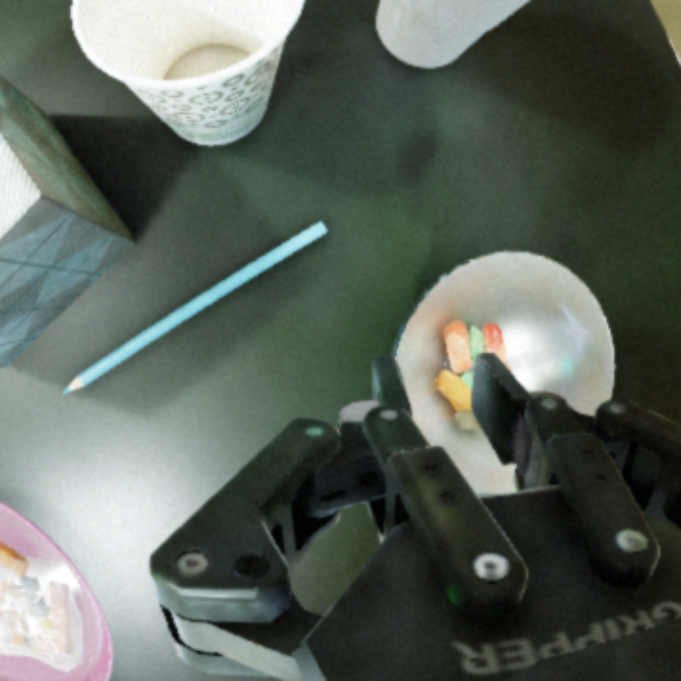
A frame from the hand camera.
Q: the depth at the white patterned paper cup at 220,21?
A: 0.223 m
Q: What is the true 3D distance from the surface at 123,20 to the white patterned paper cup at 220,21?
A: 0.063 m
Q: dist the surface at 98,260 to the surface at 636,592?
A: 0.248 m
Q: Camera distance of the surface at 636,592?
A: 0.065 m
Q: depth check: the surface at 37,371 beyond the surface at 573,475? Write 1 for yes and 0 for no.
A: 1
